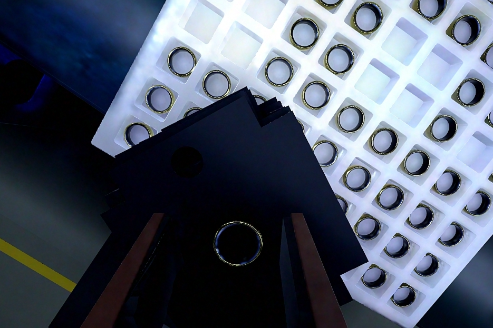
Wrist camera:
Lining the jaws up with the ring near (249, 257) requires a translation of 0.01 metres right and 0.02 metres down.
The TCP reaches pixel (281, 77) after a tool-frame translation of 0.03 metres right, 0.04 metres up and 0.15 metres forward.
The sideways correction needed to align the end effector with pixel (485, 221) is 0.22 metres right.
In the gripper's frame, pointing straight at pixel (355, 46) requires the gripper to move up.
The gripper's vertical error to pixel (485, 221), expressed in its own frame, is 0.08 metres down.
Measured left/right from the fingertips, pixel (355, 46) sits 0.09 metres right.
